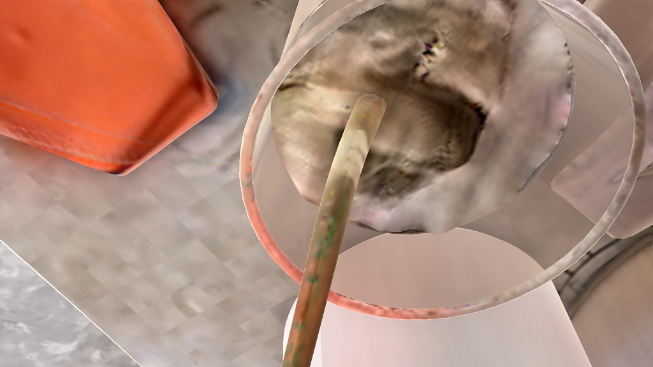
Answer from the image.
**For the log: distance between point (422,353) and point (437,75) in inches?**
3.9

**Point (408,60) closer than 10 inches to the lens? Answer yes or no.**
Yes

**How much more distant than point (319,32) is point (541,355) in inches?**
3.9

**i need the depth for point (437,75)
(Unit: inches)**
7.4

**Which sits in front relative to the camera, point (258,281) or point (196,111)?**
point (196,111)

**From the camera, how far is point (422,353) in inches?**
9.4

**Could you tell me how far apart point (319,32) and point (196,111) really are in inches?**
4.5

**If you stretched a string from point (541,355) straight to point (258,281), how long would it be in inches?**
5.0

